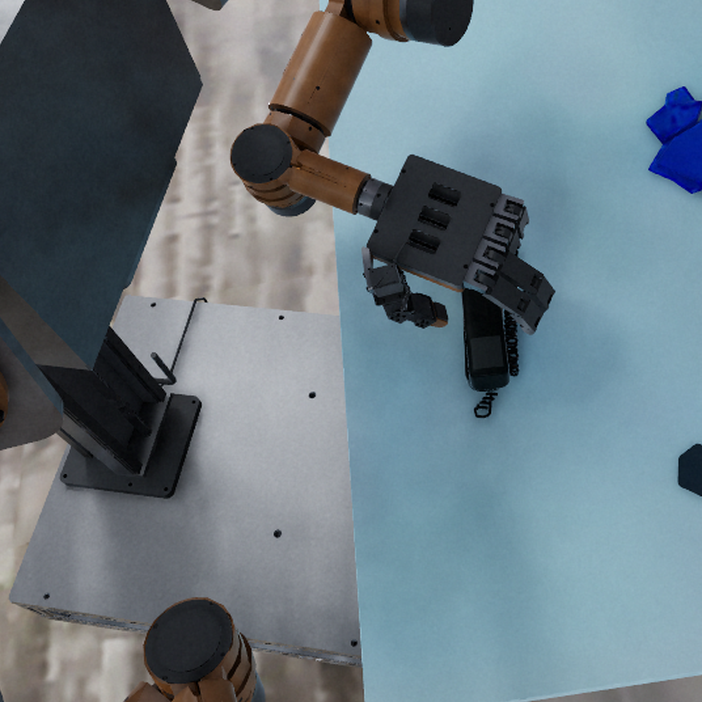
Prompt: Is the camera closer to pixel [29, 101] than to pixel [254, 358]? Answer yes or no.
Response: Yes.

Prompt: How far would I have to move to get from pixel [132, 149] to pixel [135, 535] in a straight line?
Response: About 82.4 centimeters.

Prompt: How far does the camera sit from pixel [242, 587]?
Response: About 146.0 centimeters.

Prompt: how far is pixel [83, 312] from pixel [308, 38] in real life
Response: About 50.4 centimeters.

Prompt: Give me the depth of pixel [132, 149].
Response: About 86.1 centimeters.

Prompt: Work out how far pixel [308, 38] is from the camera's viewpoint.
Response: About 113.6 centimeters.

